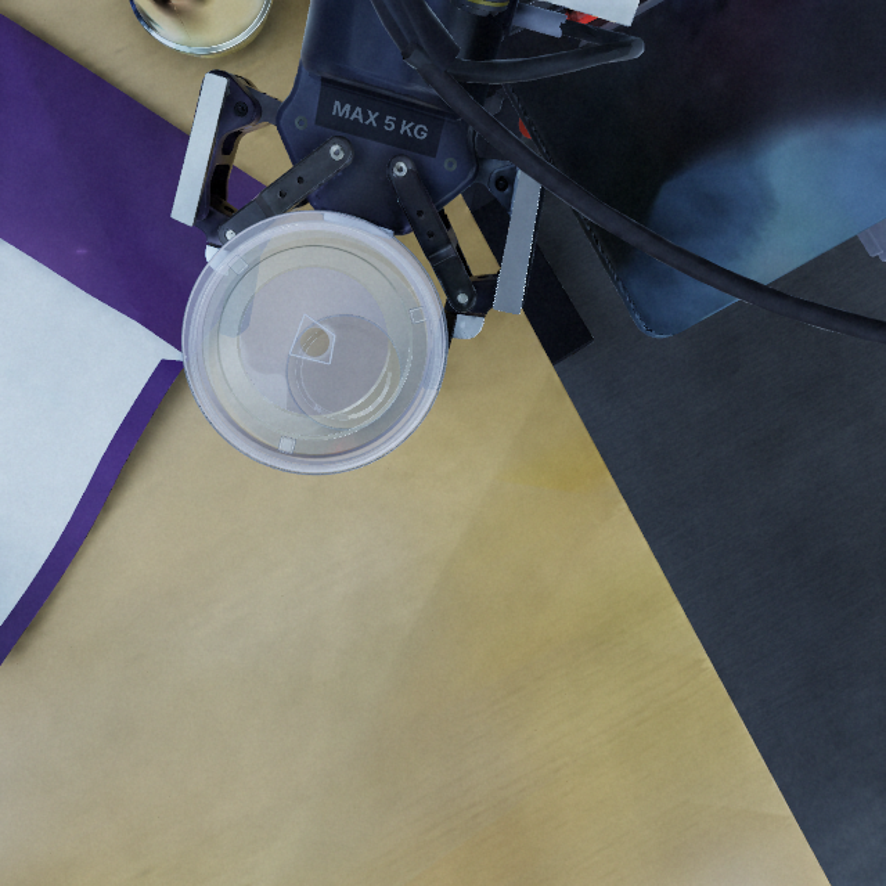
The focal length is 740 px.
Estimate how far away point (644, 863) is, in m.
0.408
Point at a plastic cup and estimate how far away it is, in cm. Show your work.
Location: (377, 398)
Endpoints: (181, 342), (448, 342)
Apparent span = 448 − 181 = 267 px
Real span ≈ 10.0 cm
Depth = focal length × real span / apparent span = 740 × 10.0 / 267 = 27.7 cm
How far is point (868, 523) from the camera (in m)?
1.164
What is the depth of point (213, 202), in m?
0.317
